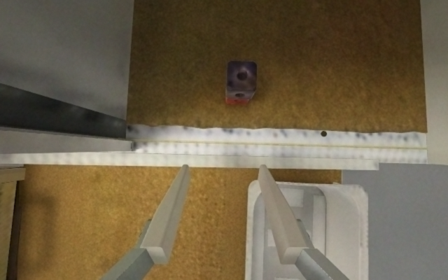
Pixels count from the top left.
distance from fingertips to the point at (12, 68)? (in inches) The point at (12, 68) sits 6.8 inches from the gripper's fingertips.
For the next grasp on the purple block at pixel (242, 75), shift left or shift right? In the photo, the purple block at pixel (242, 75) is found to the right of the gripper.
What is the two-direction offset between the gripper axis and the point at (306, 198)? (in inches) Pointing the fingers straight at the point at (306, 198) calls for a shift of 9.9 inches to the right and 11.3 inches down.
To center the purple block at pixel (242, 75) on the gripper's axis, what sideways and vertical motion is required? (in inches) The alignment correction needed for the purple block at pixel (242, 75) in the gripper frame is 0.8 inches to the right and 2.9 inches up.
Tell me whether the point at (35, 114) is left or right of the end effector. Measured against the claw, the point at (35, 114) lies left.
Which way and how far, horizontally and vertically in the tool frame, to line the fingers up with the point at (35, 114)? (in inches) Aligning the claw with the point at (35, 114) in the gripper's frame takes 5.9 inches to the left and 2.2 inches up.
